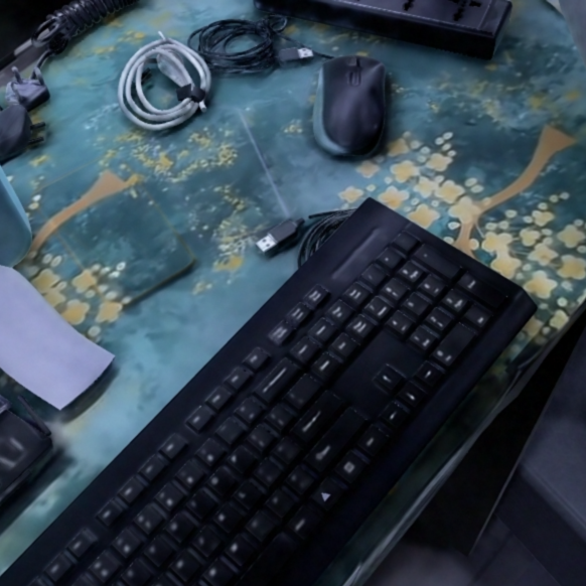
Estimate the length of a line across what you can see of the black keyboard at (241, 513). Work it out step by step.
Real size ≈ 14.9 cm
Endpoints: (148, 423), (314, 583)
Size in pixels = √((314 - 148)² + (583 - 423)²) = 231 px
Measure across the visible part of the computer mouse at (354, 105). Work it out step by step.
Real size ≈ 5.7 cm
Endpoints: (314, 105), (384, 105)
Size in pixels = 384 - 314 = 70 px
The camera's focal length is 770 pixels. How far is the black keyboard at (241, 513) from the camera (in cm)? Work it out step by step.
Distance from the camera = focal length · real size / size in pixels = 770 · 14.9 / 231 = 49.7 cm
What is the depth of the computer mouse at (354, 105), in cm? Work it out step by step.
Distance from the camera = focal length · real size / size in pixels = 770 · 5.7 / 70 = 62.7 cm
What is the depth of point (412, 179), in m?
0.617
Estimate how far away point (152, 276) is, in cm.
59.2
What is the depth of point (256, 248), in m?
0.597
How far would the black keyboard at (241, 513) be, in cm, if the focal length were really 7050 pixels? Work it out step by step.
Distance from the camera = focal length · real size / size in pixels = 7050 · 14.9 / 231 = 454.7 cm
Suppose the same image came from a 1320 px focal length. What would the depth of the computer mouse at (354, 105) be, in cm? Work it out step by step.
Distance from the camera = focal length · real size / size in pixels = 1320 · 5.7 / 70 = 107.5 cm
